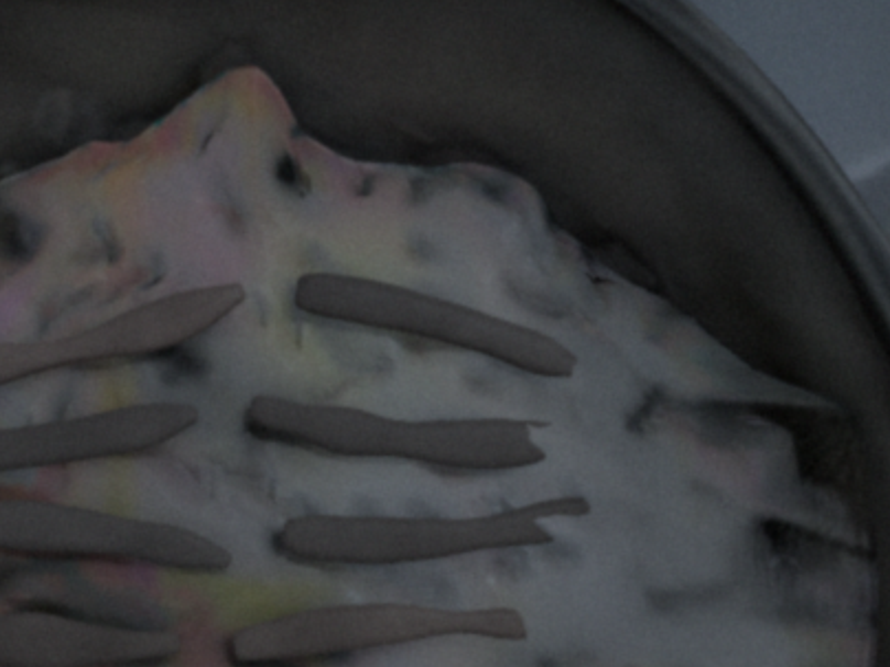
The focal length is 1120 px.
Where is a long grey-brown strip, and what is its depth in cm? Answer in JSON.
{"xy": [424, 531], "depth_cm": 30.9}
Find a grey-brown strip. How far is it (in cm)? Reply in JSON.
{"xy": [375, 617], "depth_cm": 30.4}
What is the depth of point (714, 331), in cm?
31.6
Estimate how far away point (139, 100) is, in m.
0.341
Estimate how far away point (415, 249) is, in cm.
33.6
